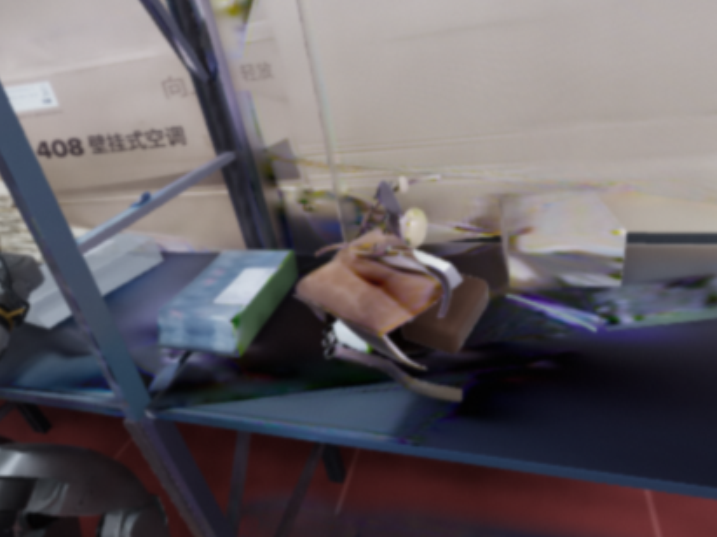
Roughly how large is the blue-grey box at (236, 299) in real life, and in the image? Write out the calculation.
True span ~ 24.0 cm
Opposite edges: (180, 350), (291, 251)
Span in pixels = sqrt((291 - 180)**2 + (350 - 251)**2) = 149 px
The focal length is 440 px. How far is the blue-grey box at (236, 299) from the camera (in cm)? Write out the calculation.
Distance = focal length * true span / span in pixels = 440 * 24.0 / 149 = 70.9 cm
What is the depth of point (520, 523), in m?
1.117
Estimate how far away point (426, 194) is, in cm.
84.5
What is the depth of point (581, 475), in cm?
45.6
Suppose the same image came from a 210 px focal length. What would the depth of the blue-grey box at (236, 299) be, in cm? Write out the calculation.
Distance = focal length * true span / span in pixels = 210 * 24.0 / 149 = 33.8 cm
